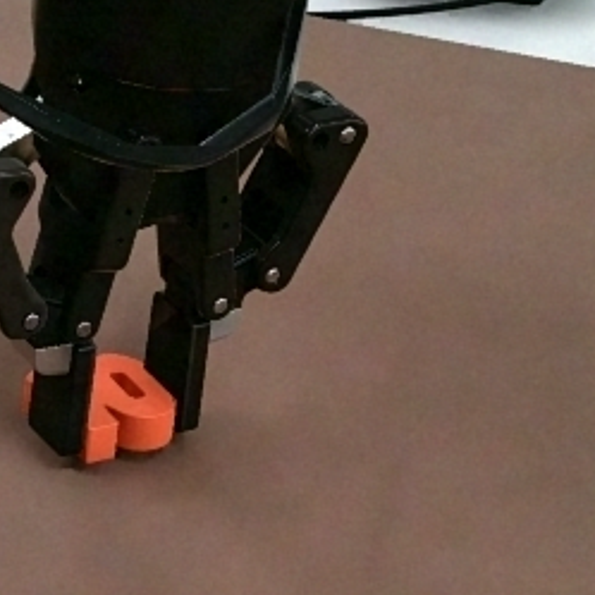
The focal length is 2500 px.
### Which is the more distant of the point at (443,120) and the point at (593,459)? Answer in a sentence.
The point at (443,120) sits farther back.

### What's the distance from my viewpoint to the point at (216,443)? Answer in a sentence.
I'd say 76.9 cm.

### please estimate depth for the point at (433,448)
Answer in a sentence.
Its depth is about 78.5 cm.

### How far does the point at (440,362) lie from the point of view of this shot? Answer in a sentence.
It's 83.3 cm away.

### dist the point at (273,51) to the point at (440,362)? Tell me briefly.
Around 19.0 cm, point to point.

